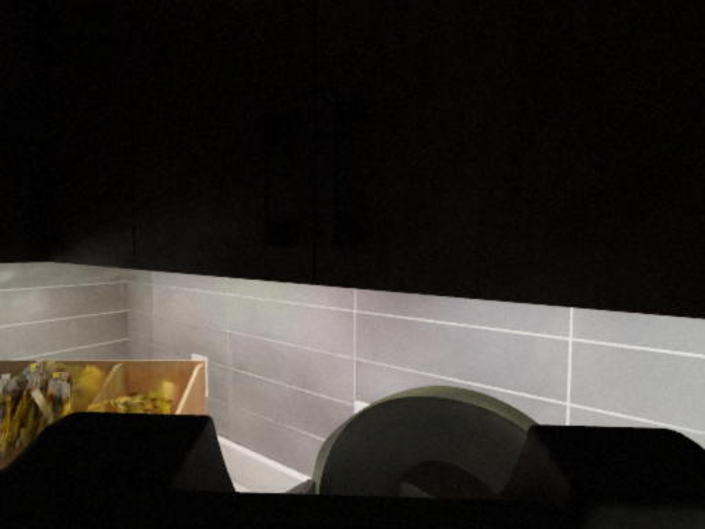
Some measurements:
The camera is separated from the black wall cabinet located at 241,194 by 522 mm.
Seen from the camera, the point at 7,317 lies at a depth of 1134 mm.
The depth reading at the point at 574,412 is 604 mm.
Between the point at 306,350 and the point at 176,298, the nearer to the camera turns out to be the point at 306,350.
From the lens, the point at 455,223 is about 356 mm away.
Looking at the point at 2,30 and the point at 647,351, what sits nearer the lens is the point at 647,351.
